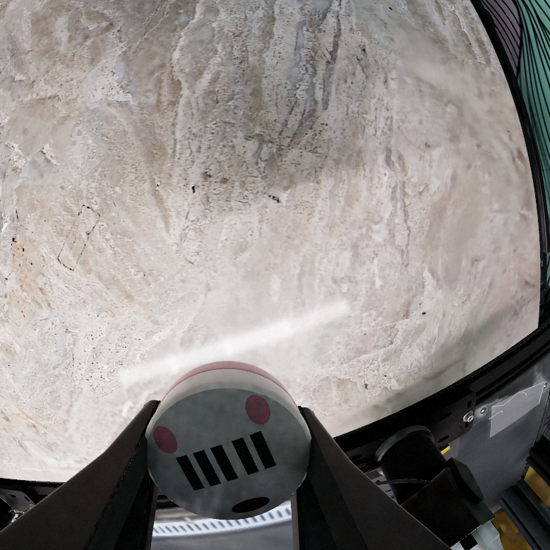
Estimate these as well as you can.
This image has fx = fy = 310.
Does the surface at (x=122, y=150) lie farther from the camera than the surface at (x=287, y=483)? Return a boolean.
True
Can you tell how far the surface at (x=198, y=225) is from the camera? Tell me briefly.
The depth of the surface at (x=198, y=225) is 219 millimetres.
Please tell me the depth of the surface at (x=35, y=416) as seen from the camera. Answer in a sentence.
In camera coordinates, the surface at (x=35, y=416) has a depth of 241 millimetres.
Can you tell how far the surface at (x=126, y=152) is from the camera? Tell me briefly.
The surface at (x=126, y=152) sits 198 millimetres from the camera.
The surface at (x=198, y=225) is how far from the surface at (x=122, y=150)? Answer in a sentence.
The actual distance between the surface at (x=122, y=150) and the surface at (x=198, y=225) is close to 83 millimetres.
Depth of the surface at (x=10, y=13) from the viewer? Answer in a sentence.
In this image, the depth of the surface at (x=10, y=13) is roughly 139 millimetres.
camera to the surface at (x=151, y=105) distance pls
Answer in a sentence.
The range from the camera to the surface at (x=151, y=105) is 192 millimetres.
